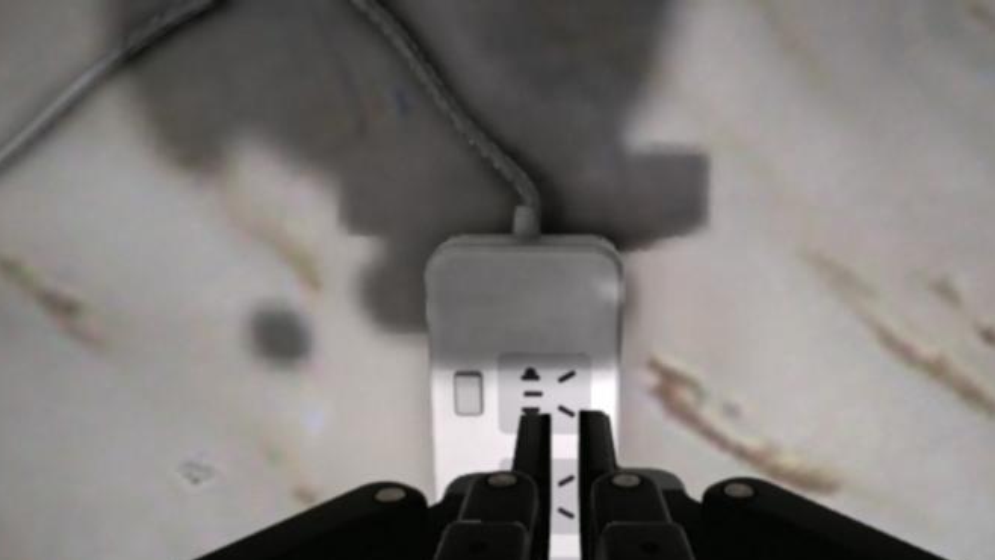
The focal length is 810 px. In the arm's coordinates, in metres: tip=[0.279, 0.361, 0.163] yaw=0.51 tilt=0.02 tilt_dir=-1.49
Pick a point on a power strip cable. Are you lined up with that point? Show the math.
Power strip cable: pixel (162, 18)
Spot straight below the gripper: (567, 329)
Offset right in the picture: about -0.148 m
Offset up in the picture: about 0.109 m
Picture right, in the arm's axes = (cos(yaw), sin(yaw)) = (cos(0.51), sin(0.51)) = (0.873, 0.488)
Picture up, in the arm's axes = (-sin(yaw), cos(yaw)) = (-0.488, 0.873)
Move = offset right * picture right + offset up * picture up = -0.148 * (0.873, 0.488) + 0.109 * (-0.488, 0.873) = (-0.182, 0.023) m
New position = tip + move = (0.279, 0.361) + (-0.182, 0.023) = (0.097, 0.384) m
Distance to move = sqrt((-0.182)^2 + 0.023^2) = 0.183 m
Lined up (within 0.02 m)? 0.183 >= 0.02, so no
